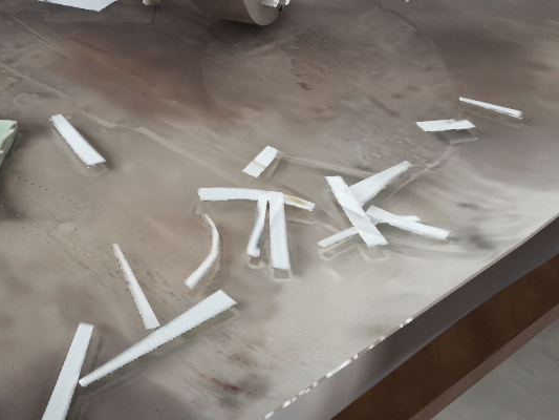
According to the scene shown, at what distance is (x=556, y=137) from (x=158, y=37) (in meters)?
0.130

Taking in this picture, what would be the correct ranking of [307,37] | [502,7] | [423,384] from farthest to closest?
[423,384] → [502,7] → [307,37]

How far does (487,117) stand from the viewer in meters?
0.237

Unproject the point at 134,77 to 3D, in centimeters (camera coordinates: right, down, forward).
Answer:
(-4.4, -4.0, 24.4)

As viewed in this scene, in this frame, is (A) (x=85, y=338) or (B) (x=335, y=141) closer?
(A) (x=85, y=338)

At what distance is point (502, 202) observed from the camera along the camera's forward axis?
194 millimetres

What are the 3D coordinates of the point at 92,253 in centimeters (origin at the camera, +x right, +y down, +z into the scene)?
(-4.0, 0.9, 17.4)

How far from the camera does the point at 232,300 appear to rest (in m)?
0.160

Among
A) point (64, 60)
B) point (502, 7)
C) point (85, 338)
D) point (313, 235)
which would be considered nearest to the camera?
point (85, 338)

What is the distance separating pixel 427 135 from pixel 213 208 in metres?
0.070

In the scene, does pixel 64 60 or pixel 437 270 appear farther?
pixel 64 60

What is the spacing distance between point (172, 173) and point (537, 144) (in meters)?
0.101

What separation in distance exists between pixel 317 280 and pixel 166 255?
0.033 metres

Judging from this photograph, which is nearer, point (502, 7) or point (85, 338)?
point (85, 338)

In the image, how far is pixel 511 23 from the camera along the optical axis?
0.299 meters

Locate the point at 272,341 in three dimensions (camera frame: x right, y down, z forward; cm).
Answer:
(-0.1, 2.5, 15.2)

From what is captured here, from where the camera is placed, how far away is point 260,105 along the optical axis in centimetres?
23.4

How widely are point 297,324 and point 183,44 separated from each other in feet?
0.453

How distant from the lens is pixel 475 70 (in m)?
0.263

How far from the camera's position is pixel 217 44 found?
0.268 metres

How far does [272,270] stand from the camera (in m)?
0.173

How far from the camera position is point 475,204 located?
19.5 cm

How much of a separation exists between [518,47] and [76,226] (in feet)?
0.569
